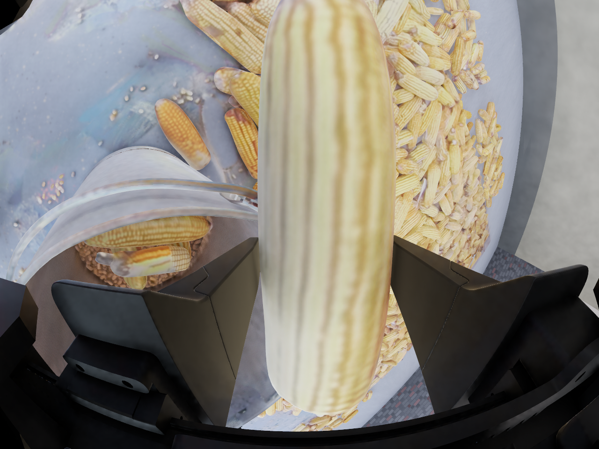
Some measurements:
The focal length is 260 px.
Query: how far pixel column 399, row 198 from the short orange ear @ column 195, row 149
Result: 69.7 cm
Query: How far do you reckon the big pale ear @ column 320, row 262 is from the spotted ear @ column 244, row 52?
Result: 43.3 cm
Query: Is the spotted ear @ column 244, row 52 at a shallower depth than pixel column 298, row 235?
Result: Nope
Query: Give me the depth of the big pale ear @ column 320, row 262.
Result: 8.1 cm
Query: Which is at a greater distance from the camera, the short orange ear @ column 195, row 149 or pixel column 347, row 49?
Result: The short orange ear @ column 195, row 149
